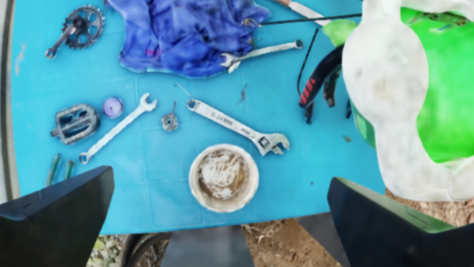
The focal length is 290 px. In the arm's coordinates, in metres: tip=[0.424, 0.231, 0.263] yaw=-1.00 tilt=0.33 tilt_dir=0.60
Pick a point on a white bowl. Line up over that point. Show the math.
White bowl: at (218, 186)
Spot straight below the gripper: (211, 146)
Offset right in the image: about 0.015 m
Offset up in the image: about -0.069 m
Image right, in the arm's axes = (cos(yaw), sin(yaw)) = (cos(-1.00), sin(-1.00)) = (0.540, -0.841)
Image up, in the arm's axes = (-sin(yaw), cos(yaw)) = (0.841, 0.540)
Move = offset right * image right + offset up * image up = 0.015 * (0.540, -0.841) + (-0.069) * (0.841, 0.540) = (-0.050, -0.050) m
New position = tip + move = (0.424, 0.231) + (-0.050, -0.050) = (0.374, 0.181) m
Length of the move = sqrt((-0.050)^2 + (-0.050)^2) = 0.071 m
Lined up before the move (within 0.02 m)? 0.071 >= 0.02, so no
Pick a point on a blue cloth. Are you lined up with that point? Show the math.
Blue cloth: at (161, 21)
Spot straight below the gripper: (211, 146)
Offset right in the image: about -0.095 m
Offset up in the image: about 0.206 m
Image right, in the arm's axes = (cos(yaw), sin(yaw)) = (cos(-1.00), sin(-1.00)) = (0.540, -0.841)
Image up, in the arm's axes = (-sin(yaw), cos(yaw)) = (0.841, 0.540)
Move = offset right * image right + offset up * image up = -0.095 * (0.540, -0.841) + 0.206 * (0.841, 0.540) = (0.122, 0.191) m
New position = tip + move = (0.424, 0.231) + (0.122, 0.191) = (0.546, 0.422) m
Length of the move = sqrt(0.122^2 + 0.191^2) = 0.227 m
Lined up (within 0.02 m)? 0.227 >= 0.02, so no
